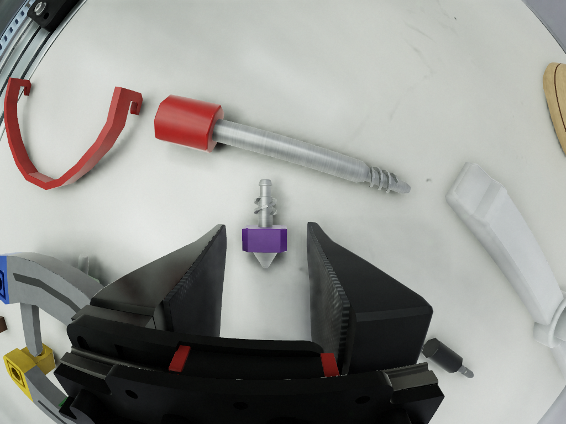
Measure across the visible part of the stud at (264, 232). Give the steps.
True span ≈ 4.3 cm
Endpoints: (264, 179), (264, 268)
Span in the image = 268 − 179 = 89 px
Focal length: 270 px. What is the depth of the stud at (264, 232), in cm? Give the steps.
Depth = focal length × true span ÷ span in the image = 270 × 4.3 ÷ 89 = 13.0 cm
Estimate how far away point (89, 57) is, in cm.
13.5
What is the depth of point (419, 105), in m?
0.139
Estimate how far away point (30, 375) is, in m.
0.105
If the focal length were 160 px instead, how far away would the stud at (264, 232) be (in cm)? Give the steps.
Depth = focal length × true span ÷ span in the image = 160 × 4.3 ÷ 89 = 7.7 cm
